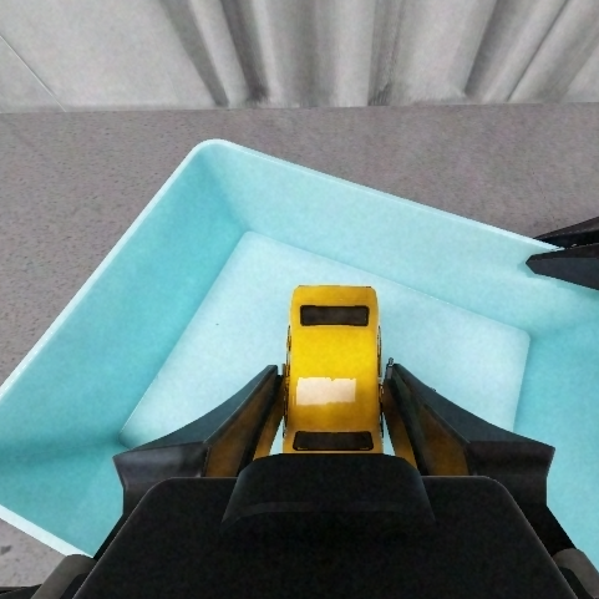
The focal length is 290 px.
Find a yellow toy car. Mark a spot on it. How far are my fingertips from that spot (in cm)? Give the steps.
Where the fingertips would meet: at (333, 381), depth ≈ 13.5 cm
Yellow toy car: at (350, 346), depth ≈ 11.8 cm
Ahead = object depth − fingertip depth = 11.8 − 13.5 = -1.7 cm
Right of the fingertips ≈ 0.7 cm
Down from the fingertips ≈ -1.7 cm
Distance = √(ahead² + right² + down²) = √((-1.7)² + 0.7² + (-1.7)²) = 2.5 cm
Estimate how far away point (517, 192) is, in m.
0.340
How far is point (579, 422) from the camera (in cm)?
17.9
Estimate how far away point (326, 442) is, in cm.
11.7
